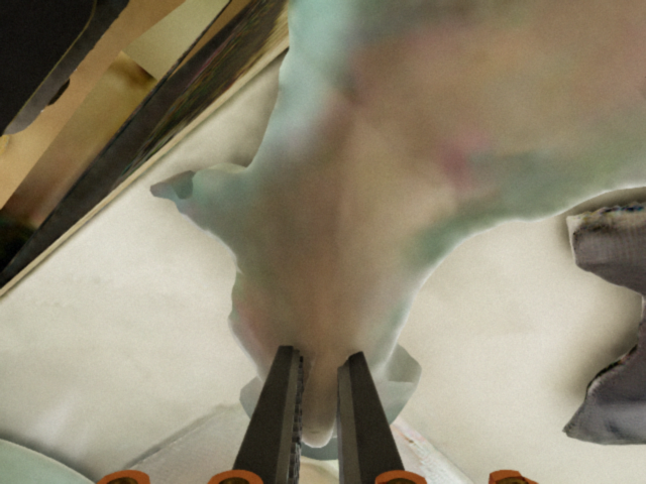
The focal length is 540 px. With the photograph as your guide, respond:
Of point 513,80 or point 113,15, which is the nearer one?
point 513,80

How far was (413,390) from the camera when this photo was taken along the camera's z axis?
0.182 meters

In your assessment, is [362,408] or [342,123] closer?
[362,408]

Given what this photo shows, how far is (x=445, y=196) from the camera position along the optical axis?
15.6 cm

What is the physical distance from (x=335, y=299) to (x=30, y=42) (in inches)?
20.51

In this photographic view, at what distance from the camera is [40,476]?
25.0 cm

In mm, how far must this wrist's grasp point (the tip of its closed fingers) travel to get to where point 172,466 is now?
157

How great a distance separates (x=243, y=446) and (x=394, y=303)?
0.217ft

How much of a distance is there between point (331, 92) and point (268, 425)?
0.290 feet

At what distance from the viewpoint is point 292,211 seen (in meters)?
0.160

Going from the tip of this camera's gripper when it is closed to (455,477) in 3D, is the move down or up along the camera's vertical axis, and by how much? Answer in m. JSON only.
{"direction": "down", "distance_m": 0.081}

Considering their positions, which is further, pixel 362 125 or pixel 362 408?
pixel 362 125

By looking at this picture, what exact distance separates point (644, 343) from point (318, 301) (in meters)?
0.136

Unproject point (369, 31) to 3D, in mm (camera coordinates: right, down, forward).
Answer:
(12, -54, 139)

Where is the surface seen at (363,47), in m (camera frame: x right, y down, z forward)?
(0.011, -0.050, 0.141)

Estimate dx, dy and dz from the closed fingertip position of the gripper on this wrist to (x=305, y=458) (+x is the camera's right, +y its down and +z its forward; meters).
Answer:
(-0.008, 0.071, 0.122)

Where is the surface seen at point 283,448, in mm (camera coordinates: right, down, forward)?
(-8, 43, 113)

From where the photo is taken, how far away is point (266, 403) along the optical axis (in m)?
0.129

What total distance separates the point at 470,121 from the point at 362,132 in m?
0.029

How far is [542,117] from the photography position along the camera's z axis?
138mm

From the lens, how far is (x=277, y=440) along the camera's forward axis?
114 millimetres

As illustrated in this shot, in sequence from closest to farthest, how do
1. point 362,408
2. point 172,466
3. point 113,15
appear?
1. point 362,408
2. point 172,466
3. point 113,15

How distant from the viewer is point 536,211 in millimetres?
155

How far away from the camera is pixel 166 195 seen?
0.176 metres

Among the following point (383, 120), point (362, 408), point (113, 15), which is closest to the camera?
point (362, 408)

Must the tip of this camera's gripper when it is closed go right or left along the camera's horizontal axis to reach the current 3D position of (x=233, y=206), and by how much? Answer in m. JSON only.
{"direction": "left", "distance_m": 0.026}

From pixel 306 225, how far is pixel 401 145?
0.116 ft
